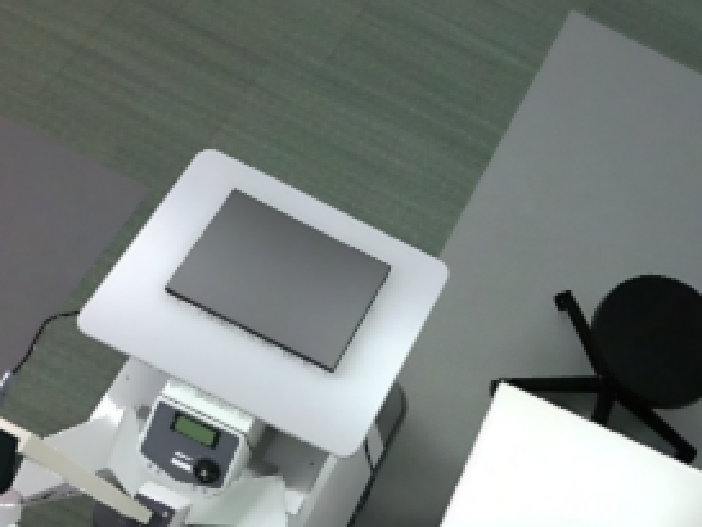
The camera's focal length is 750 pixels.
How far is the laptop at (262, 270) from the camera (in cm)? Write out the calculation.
Actual span ≈ 31.9 cm
Edges: (198, 239), (362, 319)
Apparent span = √((362 − 198)² + (319 − 239)²) = 182 px
Distance = focal length × actual span ÷ apparent span = 750 × 31.9 ÷ 182 = 131.5 cm
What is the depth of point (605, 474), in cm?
138.8
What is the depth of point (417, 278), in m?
1.38
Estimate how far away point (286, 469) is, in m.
1.36
